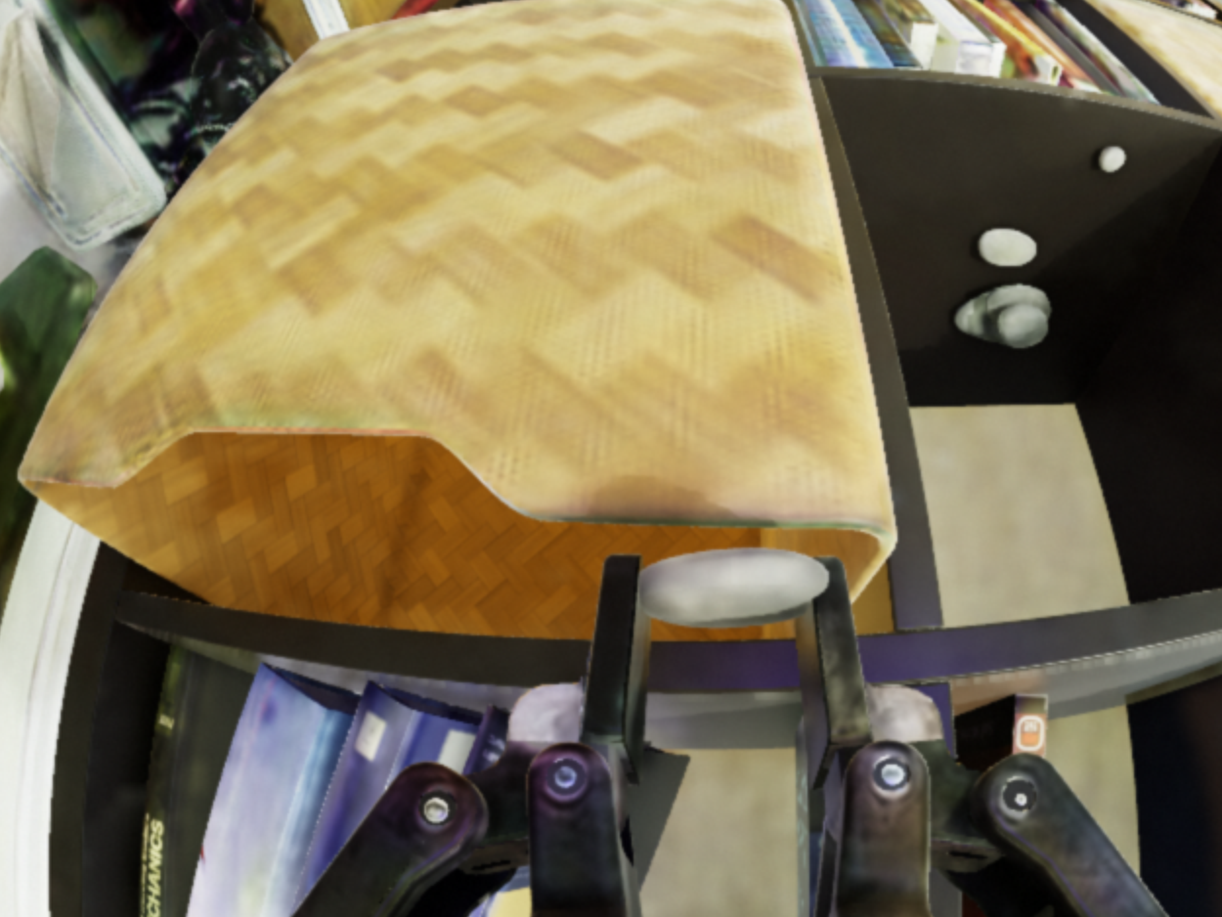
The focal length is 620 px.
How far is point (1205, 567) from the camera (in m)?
0.399
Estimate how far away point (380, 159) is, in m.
0.192
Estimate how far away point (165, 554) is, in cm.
21.2
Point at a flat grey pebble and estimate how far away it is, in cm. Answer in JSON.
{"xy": [757, 601], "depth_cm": 9.7}
